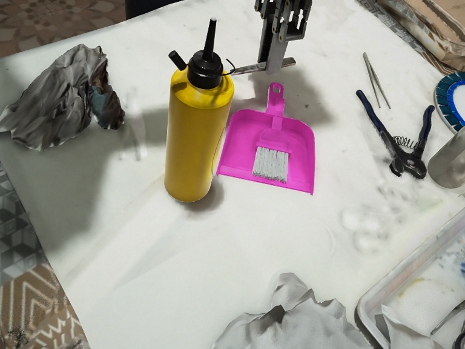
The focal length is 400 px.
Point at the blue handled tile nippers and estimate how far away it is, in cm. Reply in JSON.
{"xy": [398, 162], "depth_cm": 59.3}
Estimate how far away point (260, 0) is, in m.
0.520
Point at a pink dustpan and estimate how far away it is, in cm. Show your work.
Pixel: (300, 163)
Opposite edges: (228, 125), (314, 143)
Size in pixels = sqrt((314 - 228)^2 + (143 - 125)^2) = 88 px
True size ≈ 12.7 cm
Distance from the camera = focal length * true size / size in pixels = 400 * 12.7 / 88 = 57.7 cm
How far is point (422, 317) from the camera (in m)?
0.474
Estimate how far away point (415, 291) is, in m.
0.491
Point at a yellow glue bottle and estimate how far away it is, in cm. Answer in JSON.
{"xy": [206, 111], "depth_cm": 36.3}
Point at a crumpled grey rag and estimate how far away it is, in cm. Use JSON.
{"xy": [79, 90], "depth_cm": 53.1}
